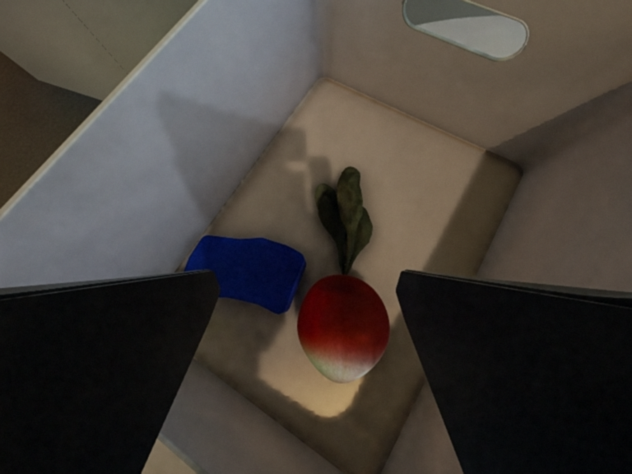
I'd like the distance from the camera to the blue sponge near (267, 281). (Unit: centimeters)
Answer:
23.6 cm
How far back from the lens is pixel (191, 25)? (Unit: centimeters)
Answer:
16.1 cm
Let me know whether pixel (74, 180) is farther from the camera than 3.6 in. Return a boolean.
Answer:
true
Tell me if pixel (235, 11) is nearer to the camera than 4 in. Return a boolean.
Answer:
false
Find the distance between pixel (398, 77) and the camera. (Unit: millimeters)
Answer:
274 mm
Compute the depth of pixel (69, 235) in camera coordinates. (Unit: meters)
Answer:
0.161 m
